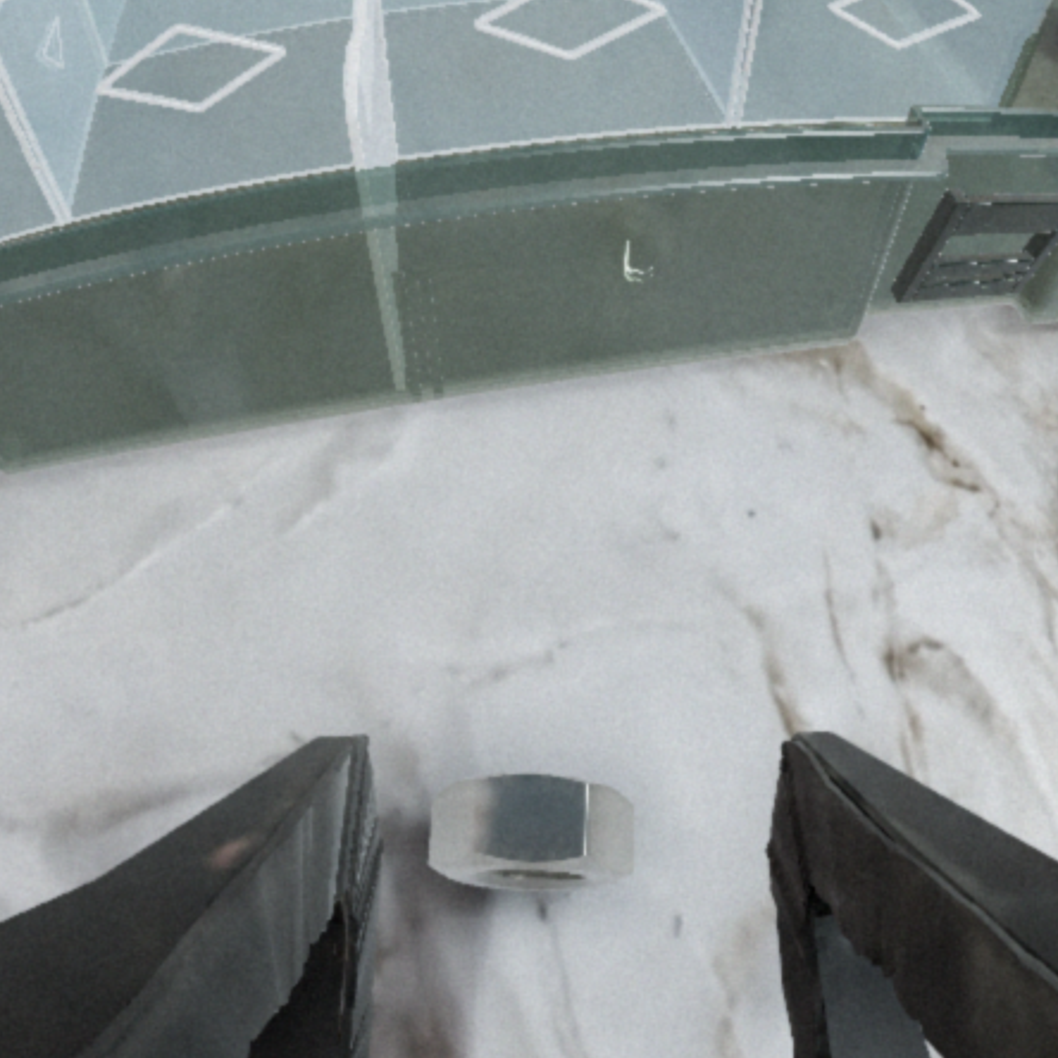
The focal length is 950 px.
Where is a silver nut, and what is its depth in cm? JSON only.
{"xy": [558, 837], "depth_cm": 10.0}
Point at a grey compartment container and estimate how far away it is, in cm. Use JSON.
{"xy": [77, 77], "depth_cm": 14.8}
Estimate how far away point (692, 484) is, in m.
0.151
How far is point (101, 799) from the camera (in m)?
0.121
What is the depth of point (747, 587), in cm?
14.1
